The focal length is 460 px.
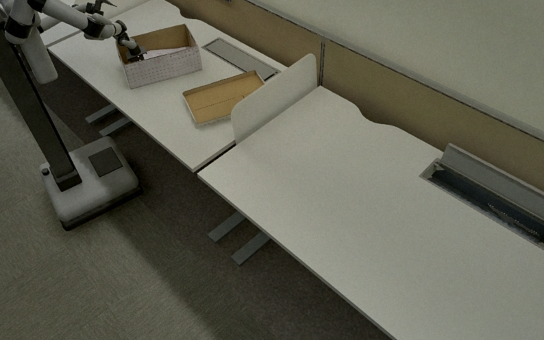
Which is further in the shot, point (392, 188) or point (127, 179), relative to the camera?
point (127, 179)

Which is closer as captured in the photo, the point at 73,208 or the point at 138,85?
the point at 138,85

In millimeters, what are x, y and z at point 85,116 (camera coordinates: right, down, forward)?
(-1375, -390, 3285)

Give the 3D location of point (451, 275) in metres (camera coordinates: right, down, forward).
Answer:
(0.602, 0.353, 1.589)

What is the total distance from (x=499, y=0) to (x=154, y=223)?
6.648ft

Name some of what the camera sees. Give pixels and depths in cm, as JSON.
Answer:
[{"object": "grey metal grommet cover", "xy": [236, 58], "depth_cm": 245.2}, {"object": "cardboard box", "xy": [192, 57], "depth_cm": 231.6}]

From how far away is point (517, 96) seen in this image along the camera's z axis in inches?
65.31

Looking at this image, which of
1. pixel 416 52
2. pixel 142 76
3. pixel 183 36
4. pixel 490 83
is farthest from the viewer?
pixel 183 36

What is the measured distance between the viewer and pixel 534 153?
168.6 centimetres

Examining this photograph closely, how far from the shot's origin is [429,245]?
1667mm

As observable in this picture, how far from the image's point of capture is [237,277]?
7.928ft

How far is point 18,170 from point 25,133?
365 millimetres

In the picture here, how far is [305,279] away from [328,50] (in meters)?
1.160

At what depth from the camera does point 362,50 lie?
2.018 meters

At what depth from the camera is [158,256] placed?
98.75 inches

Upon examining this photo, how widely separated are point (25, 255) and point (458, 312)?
222.6cm

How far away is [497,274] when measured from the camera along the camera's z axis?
158.8 centimetres

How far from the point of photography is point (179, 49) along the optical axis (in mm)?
2507
